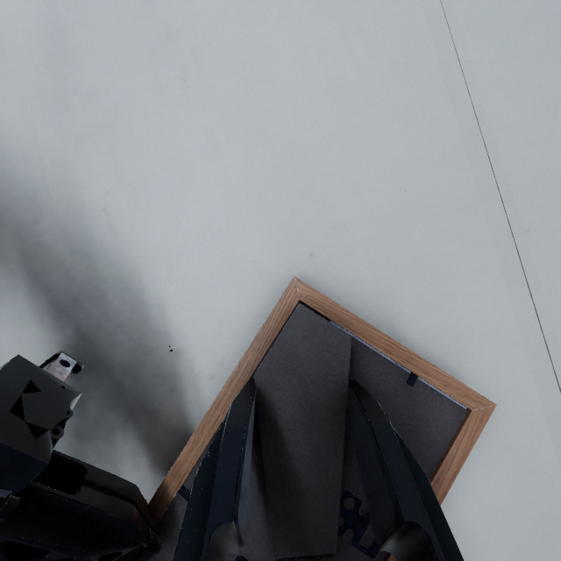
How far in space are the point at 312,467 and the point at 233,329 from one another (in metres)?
0.083

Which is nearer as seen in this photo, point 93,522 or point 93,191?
point 93,522

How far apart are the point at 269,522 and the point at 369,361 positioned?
93 mm

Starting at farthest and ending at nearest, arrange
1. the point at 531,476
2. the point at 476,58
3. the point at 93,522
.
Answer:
1. the point at 476,58
2. the point at 531,476
3. the point at 93,522

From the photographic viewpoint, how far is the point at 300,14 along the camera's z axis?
0.162 m

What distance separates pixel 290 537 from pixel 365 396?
0.259ft

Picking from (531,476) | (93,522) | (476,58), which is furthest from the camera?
(476,58)

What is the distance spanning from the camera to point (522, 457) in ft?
0.454

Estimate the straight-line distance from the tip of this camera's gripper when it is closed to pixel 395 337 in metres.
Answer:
0.072

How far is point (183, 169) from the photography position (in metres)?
0.155

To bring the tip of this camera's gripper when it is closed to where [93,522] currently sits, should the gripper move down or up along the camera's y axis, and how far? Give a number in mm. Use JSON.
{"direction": "down", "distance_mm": 41}

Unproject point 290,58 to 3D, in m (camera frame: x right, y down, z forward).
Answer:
(0.007, -0.157, 0.160)

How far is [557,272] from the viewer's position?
0.480 ft

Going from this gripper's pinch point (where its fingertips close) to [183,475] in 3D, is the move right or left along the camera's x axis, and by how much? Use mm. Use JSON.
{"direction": "left", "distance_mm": 58}

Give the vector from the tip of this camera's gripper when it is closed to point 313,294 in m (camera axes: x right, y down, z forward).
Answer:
(0.007, -0.042, 0.006)

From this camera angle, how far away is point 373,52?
0.159 metres

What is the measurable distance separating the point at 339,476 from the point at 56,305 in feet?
0.639

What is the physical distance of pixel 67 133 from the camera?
15.8cm

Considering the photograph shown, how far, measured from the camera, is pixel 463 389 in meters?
0.114

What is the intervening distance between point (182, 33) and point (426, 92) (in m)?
0.177

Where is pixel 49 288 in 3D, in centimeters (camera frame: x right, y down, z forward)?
(-15.2, 0.5, 15.0)

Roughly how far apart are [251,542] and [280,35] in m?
0.307

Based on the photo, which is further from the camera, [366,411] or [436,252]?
[436,252]

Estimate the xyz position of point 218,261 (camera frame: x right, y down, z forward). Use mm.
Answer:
(-41, -12, 150)

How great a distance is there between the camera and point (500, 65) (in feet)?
0.517

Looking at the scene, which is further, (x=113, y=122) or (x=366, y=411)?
(x=113, y=122)

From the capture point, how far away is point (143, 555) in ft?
0.320
